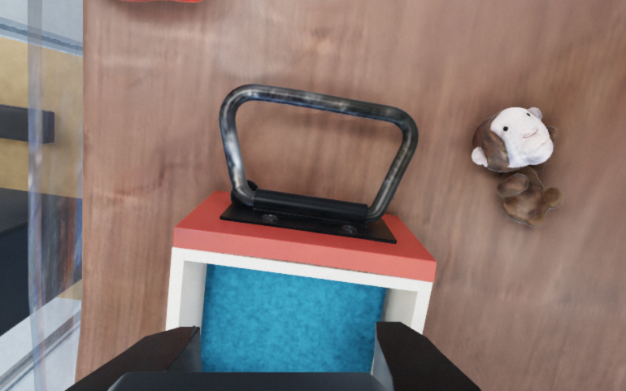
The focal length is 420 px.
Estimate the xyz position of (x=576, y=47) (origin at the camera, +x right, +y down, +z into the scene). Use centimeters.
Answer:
(15.3, -8.6, 24.5)

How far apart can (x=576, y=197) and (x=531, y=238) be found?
3.7 centimetres

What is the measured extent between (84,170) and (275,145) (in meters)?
0.120

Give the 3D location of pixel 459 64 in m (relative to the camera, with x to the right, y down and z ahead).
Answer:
(0.086, -0.077, 0.247)

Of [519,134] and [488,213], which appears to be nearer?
[519,134]

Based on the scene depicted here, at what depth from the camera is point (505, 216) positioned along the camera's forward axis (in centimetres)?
26.4

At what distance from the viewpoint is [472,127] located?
0.831 ft

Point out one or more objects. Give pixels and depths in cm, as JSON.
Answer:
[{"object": "red drawer", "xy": [297, 238], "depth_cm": 18.3}, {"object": "brown plush monkey", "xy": [497, 146], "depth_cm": 22.8}]

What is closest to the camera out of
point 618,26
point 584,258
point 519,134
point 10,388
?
point 519,134

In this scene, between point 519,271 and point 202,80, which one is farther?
point 519,271

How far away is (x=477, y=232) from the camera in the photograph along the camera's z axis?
26.6cm

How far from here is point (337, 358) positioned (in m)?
0.233

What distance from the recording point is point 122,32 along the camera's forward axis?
243 mm

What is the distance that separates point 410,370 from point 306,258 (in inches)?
3.89

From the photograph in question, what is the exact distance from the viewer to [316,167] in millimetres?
258

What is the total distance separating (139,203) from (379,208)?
5.94 inches

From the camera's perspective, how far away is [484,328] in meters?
0.278

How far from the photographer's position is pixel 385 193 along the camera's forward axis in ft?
0.710
